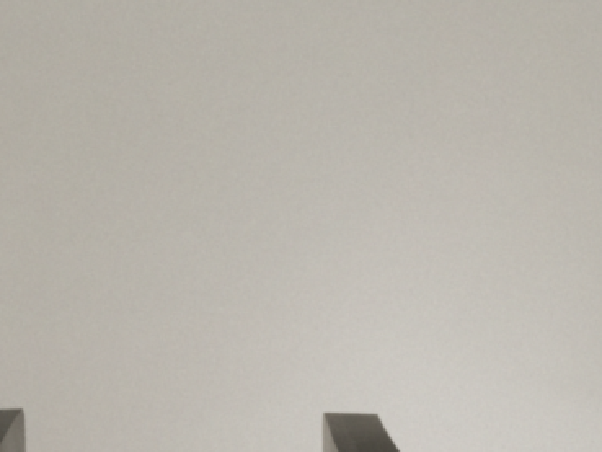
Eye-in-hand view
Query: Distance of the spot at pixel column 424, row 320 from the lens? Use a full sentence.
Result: Seen from the camera, the spot at pixel column 424, row 320 lies at a depth of 26.5 centimetres.
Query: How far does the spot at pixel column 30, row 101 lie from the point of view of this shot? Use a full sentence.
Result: Along the camera's viewing axis, the spot at pixel column 30, row 101 is 29.3 centimetres out.
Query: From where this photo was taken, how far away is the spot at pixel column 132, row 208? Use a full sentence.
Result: Relative to the camera, the spot at pixel column 132, row 208 sits at a depth of 28.0 centimetres.
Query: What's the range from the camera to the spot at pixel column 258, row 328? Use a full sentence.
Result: The range from the camera to the spot at pixel column 258, row 328 is 26.7 centimetres.
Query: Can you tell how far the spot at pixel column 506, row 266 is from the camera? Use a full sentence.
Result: Along the camera's viewing axis, the spot at pixel column 506, row 266 is 26.9 centimetres out.
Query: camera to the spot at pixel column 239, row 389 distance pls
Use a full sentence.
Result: From the viewpoint of this photo, the spot at pixel column 239, row 389 is 26.2 centimetres away.
